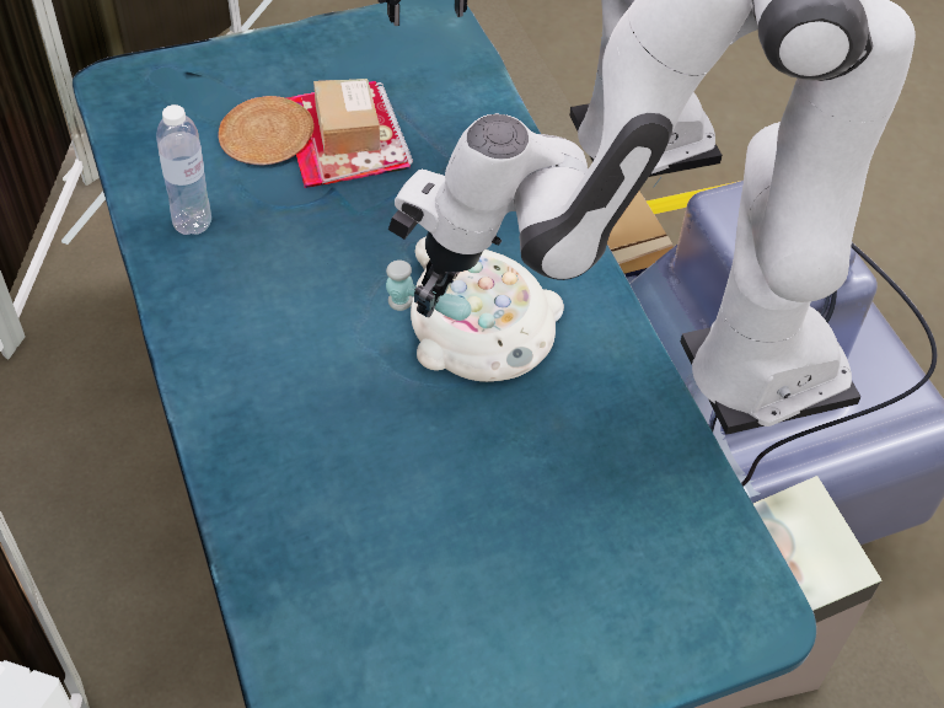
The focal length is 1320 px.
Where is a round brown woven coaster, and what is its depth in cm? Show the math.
Position in the image: (283, 138)
Edges: (218, 130), (313, 130)
Size in the image = 313 - 218 = 95 px
Physical size ≈ 15.5 cm
Depth = focal length * physical size / size in the image = 1320 * 15.5 / 95 = 215.4 cm
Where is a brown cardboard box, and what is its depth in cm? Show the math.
Position in the image: (350, 134)
Edges: (318, 118), (375, 112)
Size in the image = sqrt((375 - 318)^2 + (118 - 112)^2) = 57 px
Physical size ≈ 9.2 cm
Depth = focal length * physical size / size in the image = 1320 * 9.2 / 57 = 213.1 cm
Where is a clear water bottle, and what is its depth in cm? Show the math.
Position in the image: (186, 200)
Edges: (164, 179), (203, 173)
Size in the image = sqrt((203 - 164)^2 + (179 - 173)^2) = 39 px
Physical size ≈ 5.7 cm
Depth = focal length * physical size / size in the image = 1320 * 5.7 / 39 = 192.9 cm
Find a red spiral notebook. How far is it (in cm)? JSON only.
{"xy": [374, 164], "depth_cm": 211.2}
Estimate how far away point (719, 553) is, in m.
1.71
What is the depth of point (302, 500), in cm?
173.7
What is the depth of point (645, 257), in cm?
246.2
